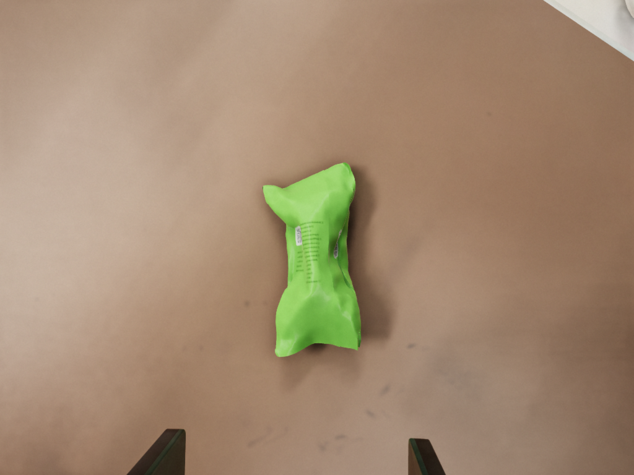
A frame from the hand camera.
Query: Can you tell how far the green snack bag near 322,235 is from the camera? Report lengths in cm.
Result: 24.8
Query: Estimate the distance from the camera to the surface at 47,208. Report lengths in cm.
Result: 28.7
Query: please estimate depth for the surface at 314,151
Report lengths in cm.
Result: 28.6
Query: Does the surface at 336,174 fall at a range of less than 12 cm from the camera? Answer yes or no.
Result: No.
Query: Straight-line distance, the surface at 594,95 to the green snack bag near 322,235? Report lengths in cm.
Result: 22.7
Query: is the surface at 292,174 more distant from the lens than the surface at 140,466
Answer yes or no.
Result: Yes.
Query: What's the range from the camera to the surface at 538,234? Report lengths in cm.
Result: 28.3
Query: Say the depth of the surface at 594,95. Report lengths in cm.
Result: 28.5
